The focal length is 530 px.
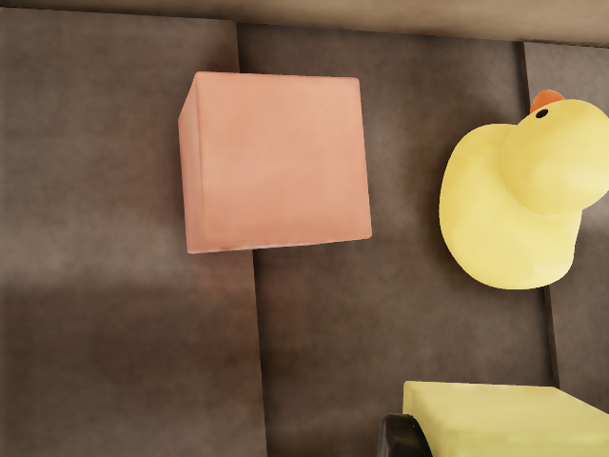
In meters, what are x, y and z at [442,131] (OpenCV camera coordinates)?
(0.044, -0.031, 0.167)

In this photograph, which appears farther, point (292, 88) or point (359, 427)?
point (359, 427)

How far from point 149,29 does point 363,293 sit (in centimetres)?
9.3

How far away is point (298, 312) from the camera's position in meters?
0.147

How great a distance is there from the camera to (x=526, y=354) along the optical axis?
171 millimetres

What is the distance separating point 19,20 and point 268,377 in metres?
0.109

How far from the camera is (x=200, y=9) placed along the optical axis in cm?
14.0

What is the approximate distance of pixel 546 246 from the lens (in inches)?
5.50

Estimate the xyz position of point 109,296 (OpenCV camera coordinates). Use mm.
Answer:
(-47, 17, 128)

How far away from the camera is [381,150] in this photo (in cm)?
16.0

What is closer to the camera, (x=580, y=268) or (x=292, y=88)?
(x=292, y=88)

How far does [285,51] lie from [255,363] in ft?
0.288

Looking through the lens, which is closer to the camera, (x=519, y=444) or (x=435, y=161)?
(x=519, y=444)

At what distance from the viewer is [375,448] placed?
0.152 meters

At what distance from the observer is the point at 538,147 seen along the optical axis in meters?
0.129

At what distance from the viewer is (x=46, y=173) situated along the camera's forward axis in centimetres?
12.6

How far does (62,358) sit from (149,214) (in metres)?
0.040
